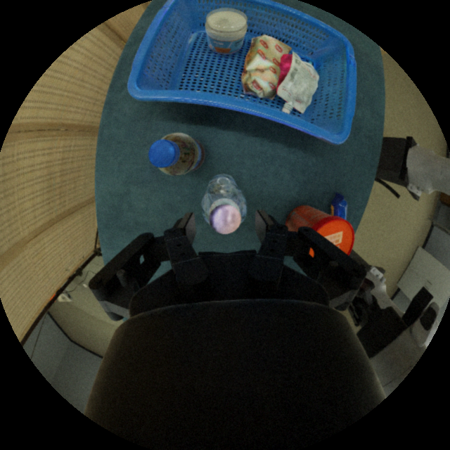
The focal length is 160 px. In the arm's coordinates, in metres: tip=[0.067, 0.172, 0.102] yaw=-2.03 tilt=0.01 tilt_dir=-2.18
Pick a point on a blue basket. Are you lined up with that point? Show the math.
Blue basket: pixel (145, 86)
Going straight down, the gripper lands at: (225, 219)
Error right in the picture ≈ -0.110 m
Error up in the picture ≈ 0.186 m
Picture right, in the arm's axes = (cos(yaw), sin(yaw)) = (cos(-2.03), sin(-2.03)) = (-0.443, -0.896)
Picture up, in the arm's axes = (-sin(yaw), cos(yaw)) = (0.896, -0.443)
Move = error right × picture right + error up × picture up = -0.110 × (-0.443, -0.896) + 0.186 × (0.896, -0.443) = (0.215, 0.016) m
New position = tip + move = (0.067, 0.172) + (0.215, 0.016) = (0.282, 0.188) m
Length of the move = √(0.215² + 0.016²) = 0.216 m
Lined up (within 0.02 m)? 0.216 ≥ 0.02, so no
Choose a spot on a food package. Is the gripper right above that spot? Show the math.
Food package: pixel (262, 78)
Going straight down, the gripper lands at: (225, 219)
Error right in the picture ≈ 0.078 m
Error up in the picture ≈ 0.213 m
Picture right, in the arm's axes = (cos(yaw), sin(yaw)) = (cos(-2.03), sin(-2.03)) = (-0.443, -0.896)
Picture up, in the arm's axes = (-sin(yaw), cos(yaw)) = (0.896, -0.443)
Move = error right × picture right + error up × picture up = 0.078 × (-0.443, -0.896) + 0.213 × (0.896, -0.443) = (0.156, -0.164) m
New position = tip + move = (0.067, 0.172) + (0.156, -0.164) = (0.223, 0.008) m
Length of the move = √(0.156² + (-0.164)²) = 0.226 m
Lined up (within 0.02 m)? 0.226 ≥ 0.02, so no
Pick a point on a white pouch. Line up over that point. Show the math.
White pouch: pixel (290, 86)
Going straight down, the gripper lands at: (225, 219)
Error right in the picture ≈ 0.126 m
Error up in the picture ≈ 0.198 m
Picture right, in the arm's axes = (cos(yaw), sin(yaw)) = (cos(-2.03), sin(-2.03)) = (-0.443, -0.896)
Picture up, in the arm's axes = (-sin(yaw), cos(yaw)) = (0.896, -0.443)
Move = error right × picture right + error up × picture up = 0.126 × (-0.443, -0.896) + 0.198 × (0.896, -0.443) = (0.122, -0.201) m
New position = tip + move = (0.067, 0.172) + (0.122, -0.201) = (0.189, -0.029) m
Length of the move = √(0.122² + (-0.201)²) = 0.235 m
Already lined up (within 0.02 m)? 0.235 ≥ 0.02, so no
